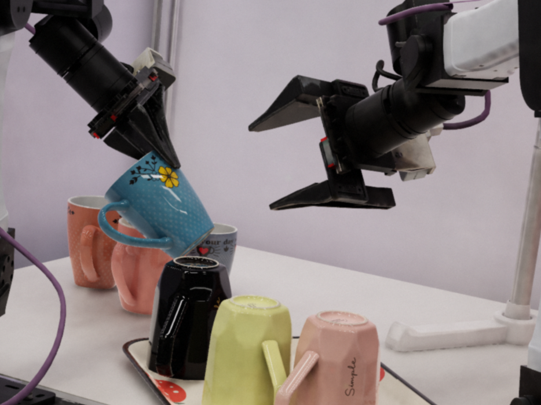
<question>Next, the distance between the spot at pixel <532, 372> and the yellow green mug @ <255, 346>. I need it in meters. Use a full sentence.</question>
<answer>Measured point to point, the spot at pixel <532, 372> and the yellow green mug @ <255, 346> are 0.30 m apart.</answer>
<question>Next, the distance between the light pink mug @ <322, 372> and the blue mug @ <153, 206>. I need it in meters. Use a full sentence.</question>
<answer>Measured point to point, the light pink mug @ <322, 372> and the blue mug @ <153, 206> are 0.35 m apart.</answer>
<question>Next, the distance between the spot at pixel <124, 82> and the spot at pixel <377, 316>. I need it in meters. Use a full sentence.</question>
<answer>Measured point to point, the spot at pixel <124, 82> and the spot at pixel <377, 316> are 0.45 m apart.</answer>
<question>Next, the distance between the spot at pixel <517, 242> and the spot at pixel <431, 24>. I need it in meters. Use a full sentence.</question>
<answer>Measured point to point, the spot at pixel <517, 242> and the spot at pixel <431, 24> are 0.69 m apart.</answer>
<question>Next, the distance between the spot at pixel <398, 271> and the spot at pixel <351, 374>. I need it in meters. Use a full sentence.</question>
<answer>Measured point to point, the spot at pixel <398, 271> and the spot at pixel <351, 374> are 0.75 m apart.</answer>
<question>Is it the light pink mug @ <322, 372> or the blue mug @ <153, 206> that's farther from the camera? Use a full sentence.</question>
<answer>Between the light pink mug @ <322, 372> and the blue mug @ <153, 206>, the one lying at greater depth is the blue mug.</answer>
<question>How far is the yellow green mug @ <255, 346> from me, looking through this camera? I need it in meters. Use a full sentence.</question>
<answer>The yellow green mug @ <255, 346> is at a depth of 1.39 m.</answer>
<question>From where the camera is, is the spot at pixel <398, 271> the more distant one compared to the spot at pixel <532, 372>? Return a boolean.</question>
<answer>true</answer>
